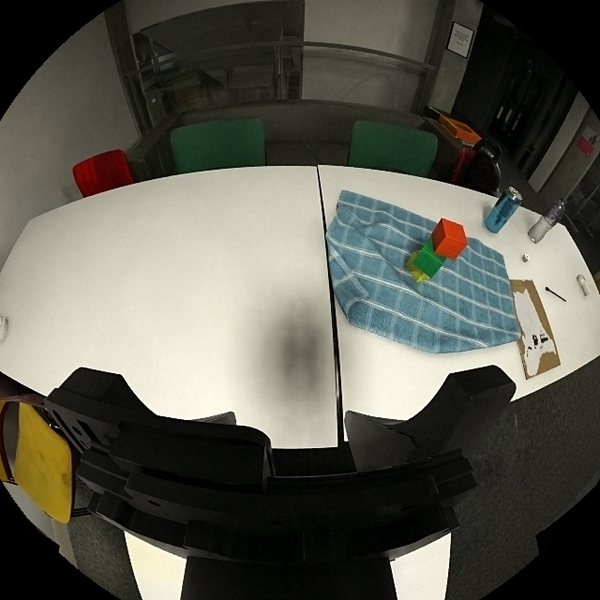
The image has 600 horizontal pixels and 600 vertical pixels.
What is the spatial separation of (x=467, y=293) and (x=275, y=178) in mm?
607

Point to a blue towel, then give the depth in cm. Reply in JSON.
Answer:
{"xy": [389, 290], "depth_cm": 47.0}

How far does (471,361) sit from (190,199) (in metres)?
0.817

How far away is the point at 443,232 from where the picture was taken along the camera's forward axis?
1.188 ft

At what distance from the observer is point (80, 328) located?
40.7cm

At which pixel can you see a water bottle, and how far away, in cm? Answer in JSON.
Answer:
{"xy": [554, 215], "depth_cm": 46.6}

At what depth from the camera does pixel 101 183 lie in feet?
3.056

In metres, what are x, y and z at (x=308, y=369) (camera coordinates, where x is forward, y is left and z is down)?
(0.399, -0.015, 0.119)

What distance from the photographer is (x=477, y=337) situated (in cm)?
41.3

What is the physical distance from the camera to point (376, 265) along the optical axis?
492mm

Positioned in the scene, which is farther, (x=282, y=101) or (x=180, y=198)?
(x=282, y=101)

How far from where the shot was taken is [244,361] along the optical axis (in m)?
0.402

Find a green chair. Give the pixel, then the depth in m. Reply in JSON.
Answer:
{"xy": [186, 142], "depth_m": 0.883}

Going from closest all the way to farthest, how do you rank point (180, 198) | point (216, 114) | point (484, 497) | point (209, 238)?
1. point (209, 238)
2. point (180, 198)
3. point (484, 497)
4. point (216, 114)

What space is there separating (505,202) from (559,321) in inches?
16.97

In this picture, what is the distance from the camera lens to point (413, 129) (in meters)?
0.879

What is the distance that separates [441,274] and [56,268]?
1.120m

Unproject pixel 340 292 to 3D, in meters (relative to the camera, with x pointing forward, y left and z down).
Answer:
(0.447, -0.077, -0.013)

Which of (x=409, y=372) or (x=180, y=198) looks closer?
(x=409, y=372)

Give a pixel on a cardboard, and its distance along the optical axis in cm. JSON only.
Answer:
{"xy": [540, 354], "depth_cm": 40.2}

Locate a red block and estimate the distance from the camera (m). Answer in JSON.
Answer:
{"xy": [446, 232], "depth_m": 0.359}

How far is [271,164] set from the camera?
4.150 feet

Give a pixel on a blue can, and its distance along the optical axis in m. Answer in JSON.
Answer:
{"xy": [502, 211], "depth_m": 0.513}
